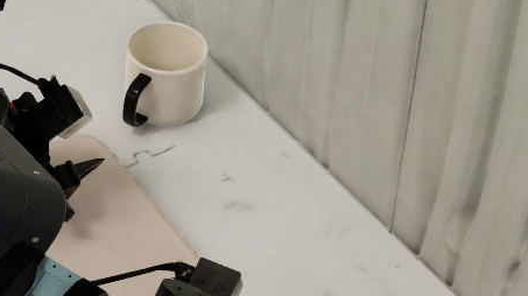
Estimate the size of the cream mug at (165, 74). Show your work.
Physical span ≈ 12.2 cm
Endpoints: (163, 125), (168, 21)
Span in pixels = sqrt((168 - 163)^2 + (125 - 21)^2) = 104 px
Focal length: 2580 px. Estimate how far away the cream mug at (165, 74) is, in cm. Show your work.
Distance from the camera = focal length * physical span / span in pixels = 2580 * 12.2 / 104 = 302.7 cm
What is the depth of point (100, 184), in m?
2.854
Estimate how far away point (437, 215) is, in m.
2.758
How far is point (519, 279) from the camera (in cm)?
266.8
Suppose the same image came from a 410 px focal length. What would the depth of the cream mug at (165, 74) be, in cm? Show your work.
Distance from the camera = focal length * physical span / span in pixels = 410 * 12.2 / 104 = 48.1 cm
